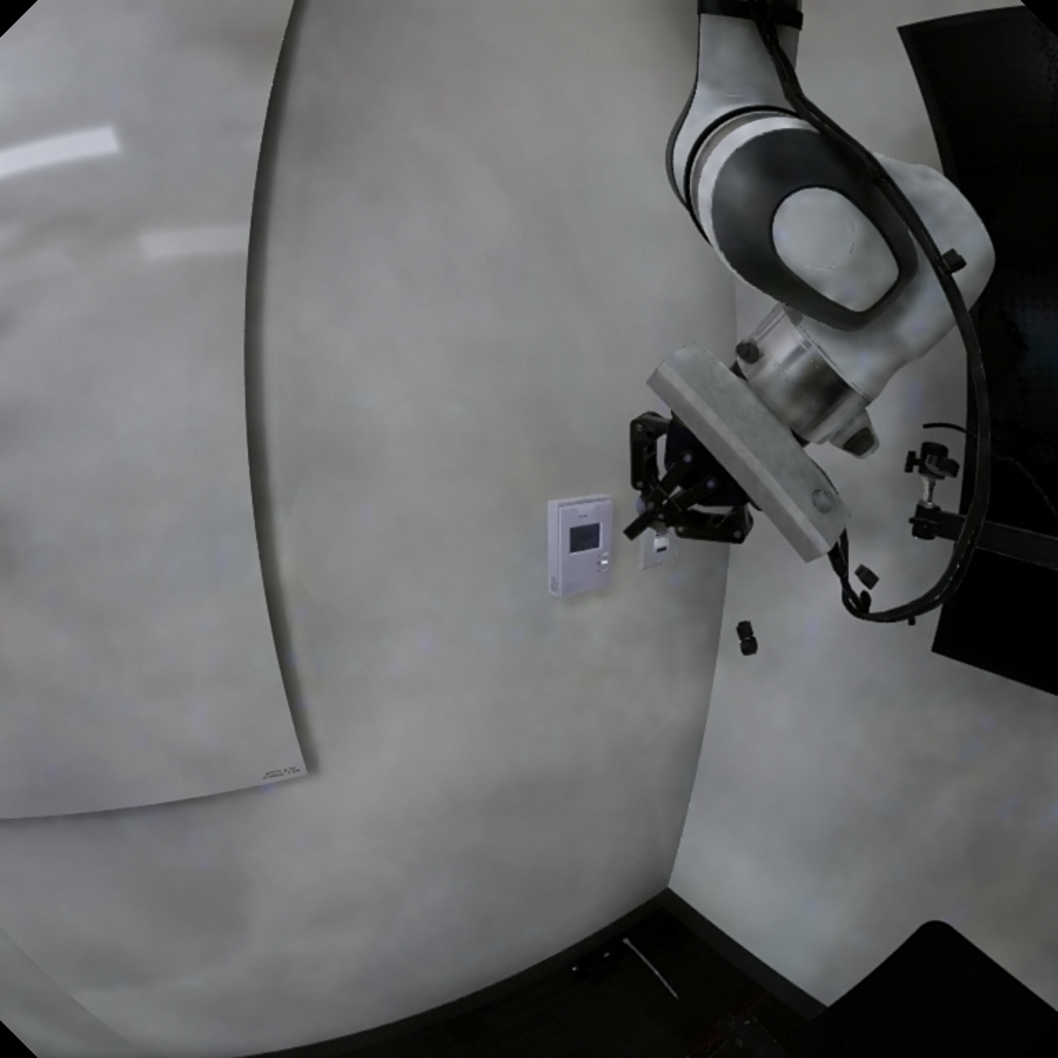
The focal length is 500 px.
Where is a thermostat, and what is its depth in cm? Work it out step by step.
Pixel: (584, 543)
Edge pixels: (580, 497), (580, 592)
Span in the image = 592 - 497 = 95 px
Physical span ≈ 11.6 cm
Distance from the camera = focal length * physical span / span in the image = 500 * 11.6 / 95 = 61.1 cm
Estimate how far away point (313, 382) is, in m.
0.42
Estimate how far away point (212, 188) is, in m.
0.31
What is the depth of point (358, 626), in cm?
49.1
